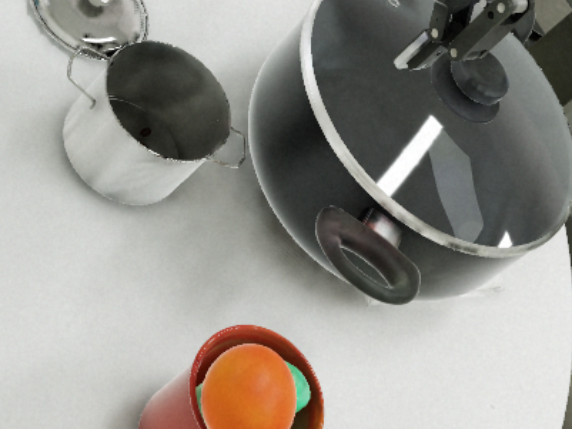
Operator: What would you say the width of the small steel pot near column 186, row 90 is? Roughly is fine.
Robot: 11 cm
